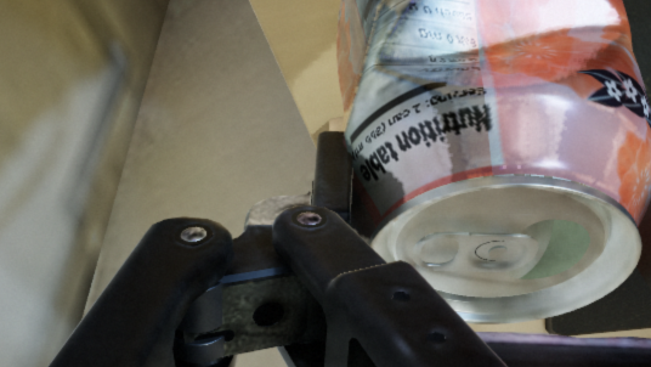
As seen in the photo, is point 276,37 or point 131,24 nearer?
point 276,37

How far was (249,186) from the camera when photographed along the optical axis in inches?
30.28

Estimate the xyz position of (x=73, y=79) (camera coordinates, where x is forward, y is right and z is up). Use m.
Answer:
(0.780, -0.266, 0.110)

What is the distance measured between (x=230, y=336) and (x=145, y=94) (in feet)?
2.76

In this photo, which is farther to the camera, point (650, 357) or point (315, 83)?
point (315, 83)

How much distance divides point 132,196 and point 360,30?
0.67 metres

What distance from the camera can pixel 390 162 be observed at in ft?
0.46

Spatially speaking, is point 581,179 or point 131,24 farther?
point 131,24

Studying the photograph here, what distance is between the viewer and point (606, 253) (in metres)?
0.15

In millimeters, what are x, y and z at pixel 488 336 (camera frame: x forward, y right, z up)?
(100, 22, -21)

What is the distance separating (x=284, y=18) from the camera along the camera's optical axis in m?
0.33

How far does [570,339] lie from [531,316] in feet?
0.23

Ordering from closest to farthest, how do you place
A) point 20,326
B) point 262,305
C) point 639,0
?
point 262,305, point 639,0, point 20,326

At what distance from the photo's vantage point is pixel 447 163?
0.435 ft

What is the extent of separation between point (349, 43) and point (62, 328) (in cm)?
58.9

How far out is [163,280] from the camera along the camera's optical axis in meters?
0.10

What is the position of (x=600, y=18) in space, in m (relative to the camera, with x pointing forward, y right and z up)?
(0.161, 0.060, 0.036)

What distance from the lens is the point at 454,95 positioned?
134 millimetres

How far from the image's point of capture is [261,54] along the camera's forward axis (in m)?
0.91

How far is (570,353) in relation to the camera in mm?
96

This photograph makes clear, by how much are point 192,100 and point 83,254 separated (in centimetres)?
24.1

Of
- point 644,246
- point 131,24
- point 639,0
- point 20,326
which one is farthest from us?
point 131,24

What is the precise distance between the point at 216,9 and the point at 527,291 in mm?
894
